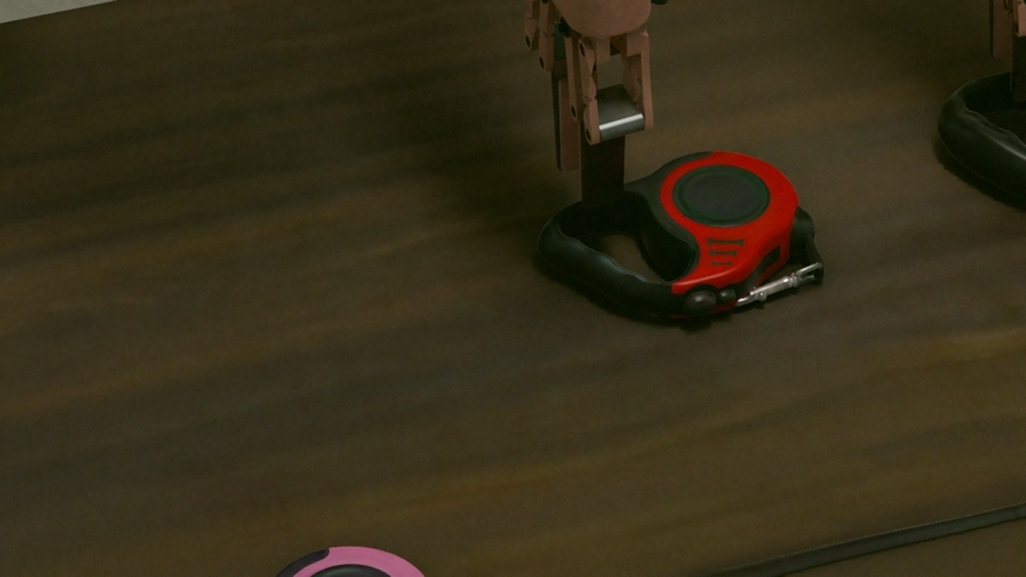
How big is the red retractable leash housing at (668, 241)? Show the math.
Real size ~ 12.4 cm
Edges: (558, 269), (803, 208)
Size in pixels = sqrt((803 - 558)**2 + (269 - 208)**2) = 252 px
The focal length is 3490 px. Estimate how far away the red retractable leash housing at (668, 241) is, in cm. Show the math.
Depth = focal length * real size / size in pixels = 3490 * 12.4 / 252 = 171.7 cm
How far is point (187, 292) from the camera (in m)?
1.71
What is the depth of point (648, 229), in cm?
171.2
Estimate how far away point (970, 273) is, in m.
1.72
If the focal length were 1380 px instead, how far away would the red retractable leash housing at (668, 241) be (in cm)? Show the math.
Depth = focal length * real size / size in pixels = 1380 * 12.4 / 252 = 67.9 cm
